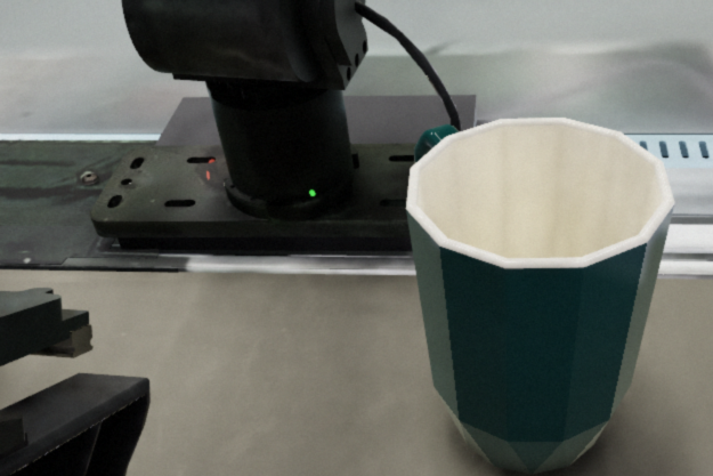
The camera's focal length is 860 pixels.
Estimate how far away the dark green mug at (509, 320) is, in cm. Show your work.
Real size ≈ 12.4 cm
Edge pixels: (478, 453), (558, 117)
Size in the image = √((558 − 478)² + (453 − 117)²) = 345 px
Depth = focal length × real size / size in the image = 860 × 12.4 / 345 = 30.9 cm
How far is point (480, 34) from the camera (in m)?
0.61
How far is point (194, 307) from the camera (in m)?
0.41
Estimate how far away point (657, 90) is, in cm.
53.7
